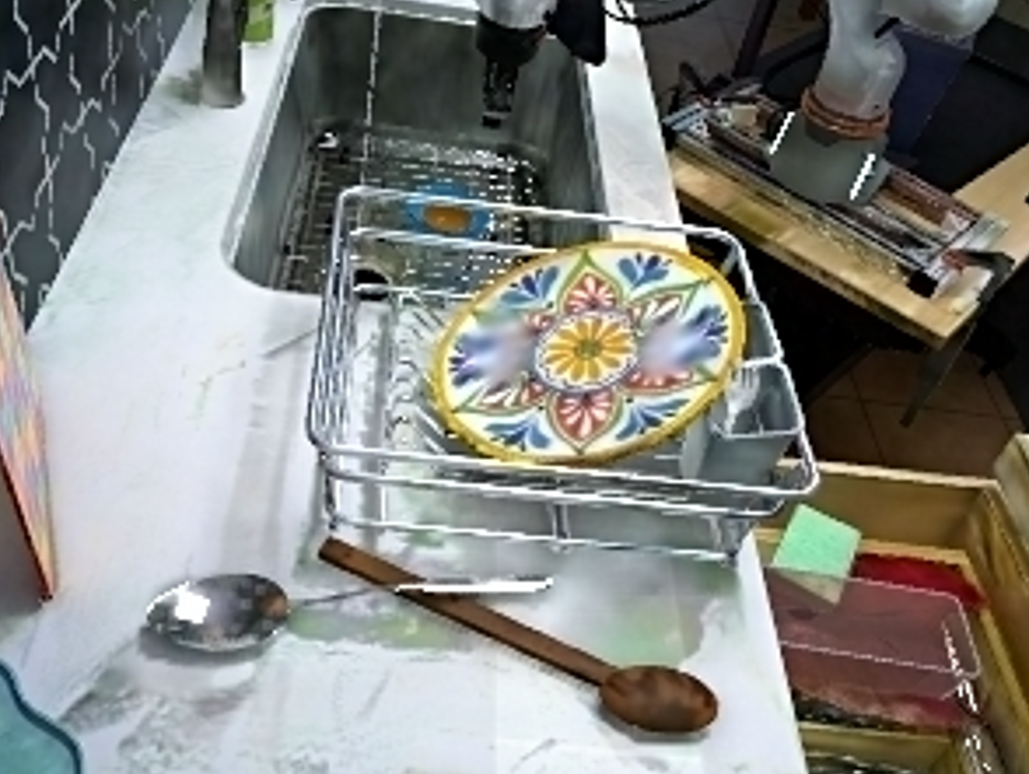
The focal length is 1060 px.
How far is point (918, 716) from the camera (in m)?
0.95
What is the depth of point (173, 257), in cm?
106.0
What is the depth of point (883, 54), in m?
1.51
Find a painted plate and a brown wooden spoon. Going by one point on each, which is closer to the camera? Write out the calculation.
Painted plate: pixel (638, 358), depth ~ 88.6 cm
Brown wooden spoon: pixel (635, 698), depth ~ 74.6 cm
Comparison: 74.6 < 88.6
Closer: brown wooden spoon
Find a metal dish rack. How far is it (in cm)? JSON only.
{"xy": [330, 450], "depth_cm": 72.7}
